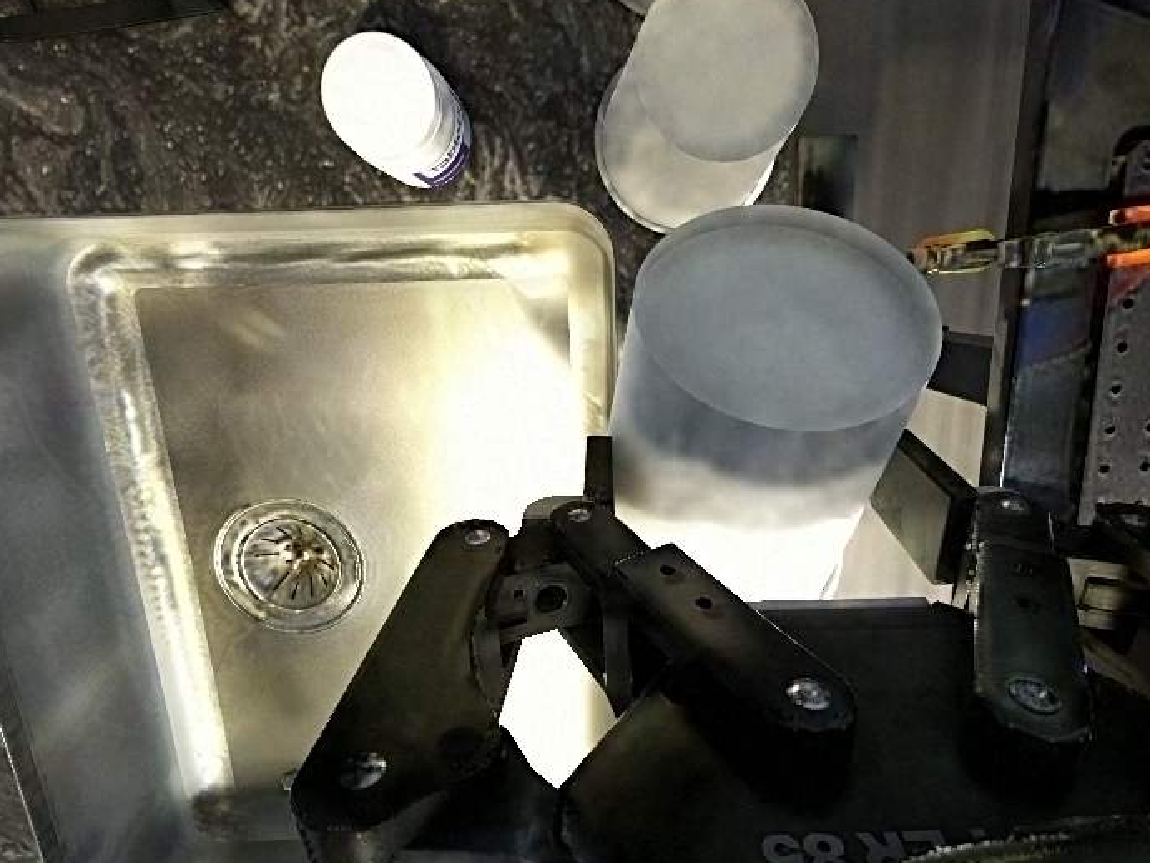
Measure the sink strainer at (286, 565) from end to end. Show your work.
Actual size ≈ 8.3 cm
Endpoints: (240, 565), (340, 565)
Size in the image = 340 − 240 = 100 px
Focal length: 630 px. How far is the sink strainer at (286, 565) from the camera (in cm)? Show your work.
Distance from the camera = focal length × actual size / size in the image = 630 × 8.3 / 100 = 52.3 cm
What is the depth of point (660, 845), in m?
0.06
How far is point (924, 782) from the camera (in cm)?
7.0
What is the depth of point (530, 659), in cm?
54.8
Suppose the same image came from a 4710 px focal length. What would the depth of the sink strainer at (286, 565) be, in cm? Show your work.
Distance from the camera = focal length × actual size / size in the image = 4710 × 8.3 / 100 = 390.9 cm
